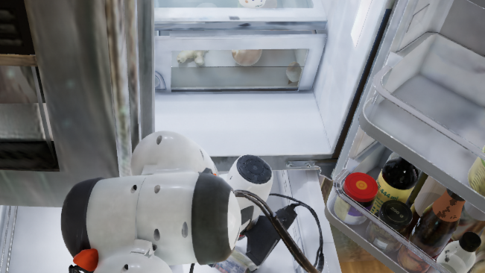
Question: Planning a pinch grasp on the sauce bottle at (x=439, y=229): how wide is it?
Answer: 58 millimeters

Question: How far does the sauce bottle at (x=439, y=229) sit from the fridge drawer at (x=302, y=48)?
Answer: 564 millimeters

